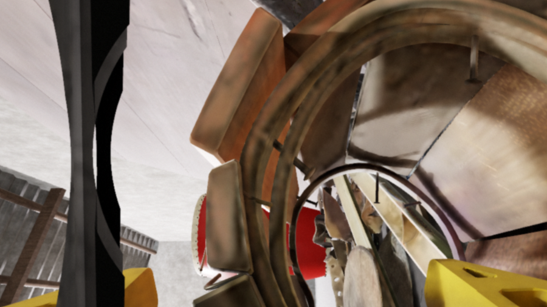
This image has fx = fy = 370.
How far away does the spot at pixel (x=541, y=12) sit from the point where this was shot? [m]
0.109 meters
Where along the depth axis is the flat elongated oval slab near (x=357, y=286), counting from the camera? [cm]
62.0 centimeters
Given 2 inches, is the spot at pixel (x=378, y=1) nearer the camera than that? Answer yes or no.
no
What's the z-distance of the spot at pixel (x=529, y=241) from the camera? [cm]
19.8 centimeters
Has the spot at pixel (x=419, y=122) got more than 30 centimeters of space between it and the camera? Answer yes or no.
no
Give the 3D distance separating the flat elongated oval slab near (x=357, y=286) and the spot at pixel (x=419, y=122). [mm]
474 millimeters
